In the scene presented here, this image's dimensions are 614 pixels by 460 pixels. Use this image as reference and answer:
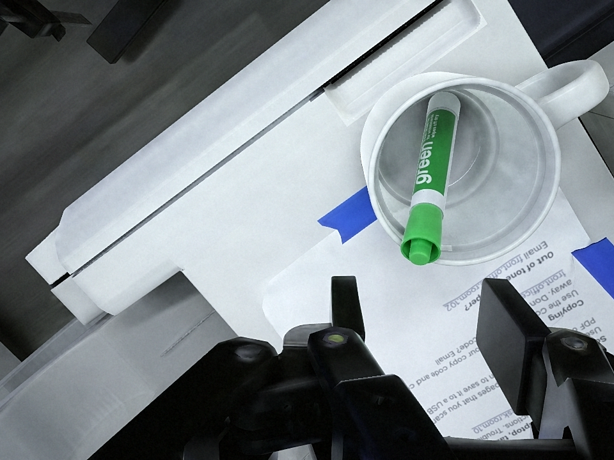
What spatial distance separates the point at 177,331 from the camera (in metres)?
0.498

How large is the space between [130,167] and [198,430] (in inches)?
13.88

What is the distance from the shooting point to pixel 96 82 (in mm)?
1341

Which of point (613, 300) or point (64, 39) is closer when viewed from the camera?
point (613, 300)

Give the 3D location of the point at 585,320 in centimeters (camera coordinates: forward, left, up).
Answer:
(40.7, -19.9, -6.5)

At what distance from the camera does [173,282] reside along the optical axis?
495 millimetres

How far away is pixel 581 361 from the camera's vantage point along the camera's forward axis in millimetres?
116

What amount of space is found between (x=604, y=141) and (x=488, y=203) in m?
0.156

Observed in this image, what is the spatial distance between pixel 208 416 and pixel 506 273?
0.338 metres

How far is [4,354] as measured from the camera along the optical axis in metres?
1.449

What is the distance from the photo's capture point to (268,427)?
12.1 cm

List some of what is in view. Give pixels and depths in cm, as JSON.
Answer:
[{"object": "green marker", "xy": [428, 176], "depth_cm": 28.4}]

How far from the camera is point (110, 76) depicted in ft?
4.384

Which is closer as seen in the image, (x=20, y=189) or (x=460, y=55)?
(x=460, y=55)

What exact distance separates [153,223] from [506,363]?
0.976 feet

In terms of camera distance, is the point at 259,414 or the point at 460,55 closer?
the point at 259,414

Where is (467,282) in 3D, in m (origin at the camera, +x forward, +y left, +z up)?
(0.401, -0.113, -0.037)

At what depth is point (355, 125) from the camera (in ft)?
1.211
